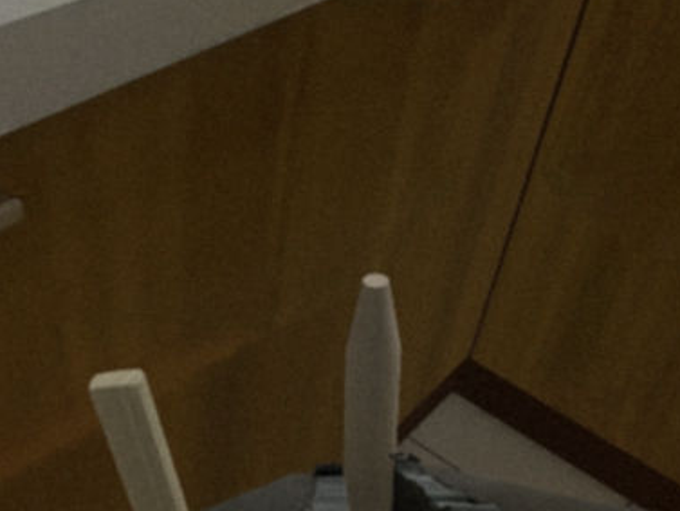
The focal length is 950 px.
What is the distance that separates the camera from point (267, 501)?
64 mm

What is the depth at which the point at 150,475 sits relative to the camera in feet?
0.45

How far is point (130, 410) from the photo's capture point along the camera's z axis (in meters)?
0.13

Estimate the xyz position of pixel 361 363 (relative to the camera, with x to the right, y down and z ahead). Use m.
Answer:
(0.002, 0.009, 0.076)

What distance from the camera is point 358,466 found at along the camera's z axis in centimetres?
8.3

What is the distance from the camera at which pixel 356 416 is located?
80mm

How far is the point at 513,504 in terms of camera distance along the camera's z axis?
53 millimetres

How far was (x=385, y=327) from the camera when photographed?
75 millimetres

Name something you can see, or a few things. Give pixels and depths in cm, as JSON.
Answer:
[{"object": "chopstick", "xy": [150, 499], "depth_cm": 13.9}]

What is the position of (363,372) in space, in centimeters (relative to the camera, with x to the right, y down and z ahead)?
(0.2, 1.0, 7.7)

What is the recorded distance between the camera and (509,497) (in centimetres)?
5.8
